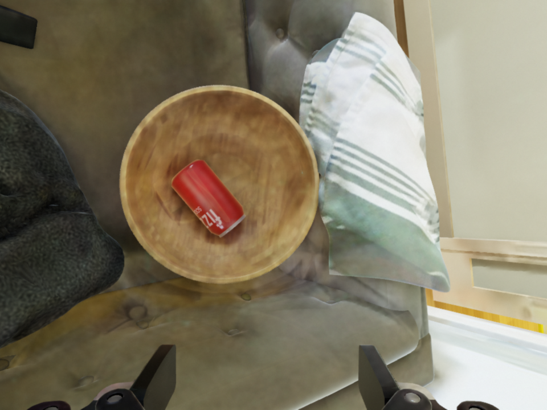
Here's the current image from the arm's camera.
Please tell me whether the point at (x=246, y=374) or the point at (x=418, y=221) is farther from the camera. The point at (x=418, y=221)
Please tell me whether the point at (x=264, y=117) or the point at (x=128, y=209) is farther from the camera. The point at (x=264, y=117)
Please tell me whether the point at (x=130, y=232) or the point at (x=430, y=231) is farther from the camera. The point at (x=130, y=232)
